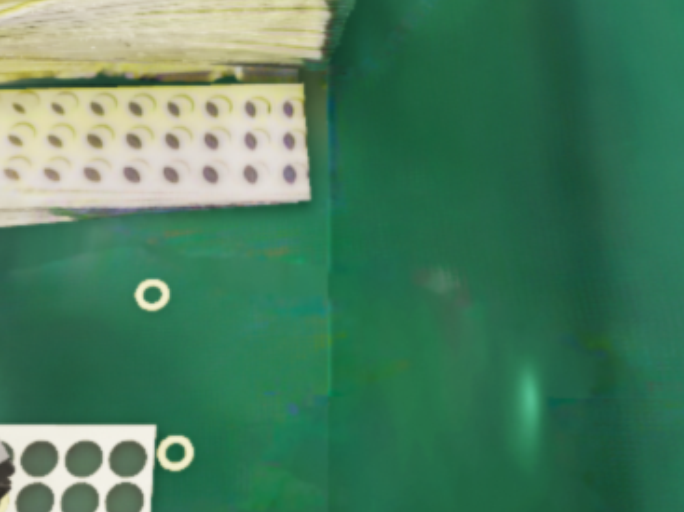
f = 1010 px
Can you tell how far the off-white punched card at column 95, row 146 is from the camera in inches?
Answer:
30.0
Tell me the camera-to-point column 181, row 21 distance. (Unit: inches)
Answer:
28.7
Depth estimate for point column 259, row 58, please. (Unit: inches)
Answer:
29.7
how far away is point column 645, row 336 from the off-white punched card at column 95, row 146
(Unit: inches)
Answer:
16.9
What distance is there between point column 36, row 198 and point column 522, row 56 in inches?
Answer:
15.8
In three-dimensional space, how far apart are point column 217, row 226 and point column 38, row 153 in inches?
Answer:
5.7
